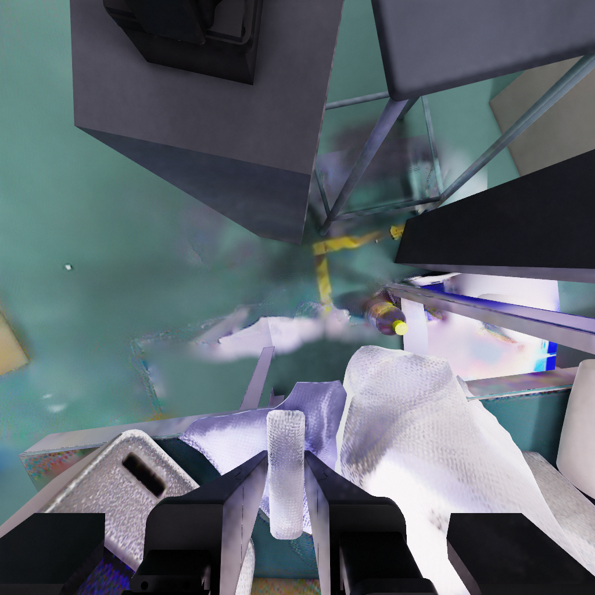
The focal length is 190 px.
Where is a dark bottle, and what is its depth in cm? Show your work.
Pixel: (378, 308)
Endpoints: (374, 327), (392, 305)
Apparent span = √((392 − 374)² + (327 − 305)²) = 28 px
Real span ≈ 8.3 cm
Depth = focal length × real span / apparent span = 190 × 8.3 / 28 = 56.3 cm
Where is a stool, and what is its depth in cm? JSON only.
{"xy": [405, 28], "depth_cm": 20.1}
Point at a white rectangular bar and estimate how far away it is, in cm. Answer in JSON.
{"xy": [279, 470], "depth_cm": 13.0}
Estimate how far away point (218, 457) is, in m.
0.144
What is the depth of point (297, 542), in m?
0.170
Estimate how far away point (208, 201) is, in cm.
23.9
